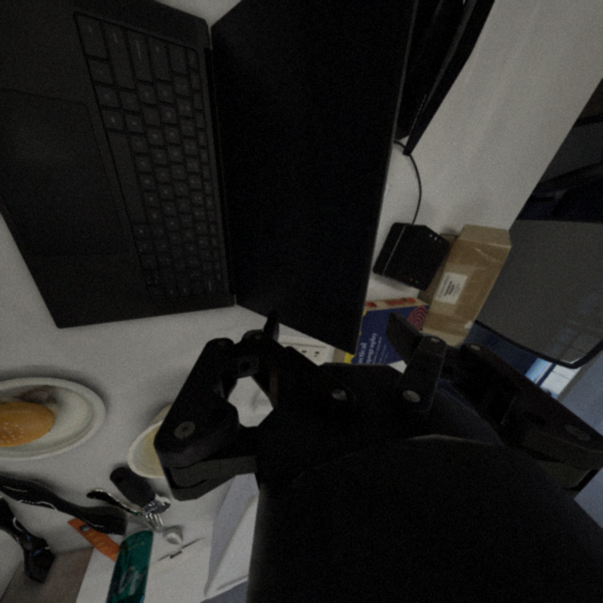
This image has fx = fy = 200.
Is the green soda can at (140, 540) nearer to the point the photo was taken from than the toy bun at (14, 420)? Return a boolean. false
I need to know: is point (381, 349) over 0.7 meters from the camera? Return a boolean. false
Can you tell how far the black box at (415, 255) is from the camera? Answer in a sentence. The camera sees the black box at (415, 255) at a depth of 0.410 meters.
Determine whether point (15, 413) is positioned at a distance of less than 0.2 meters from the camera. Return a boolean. false
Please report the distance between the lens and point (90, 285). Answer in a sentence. The estimated depth of point (90, 285) from the camera is 0.265 meters.
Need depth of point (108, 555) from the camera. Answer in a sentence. Along the camera's viewing axis, point (108, 555) is 0.464 meters out.
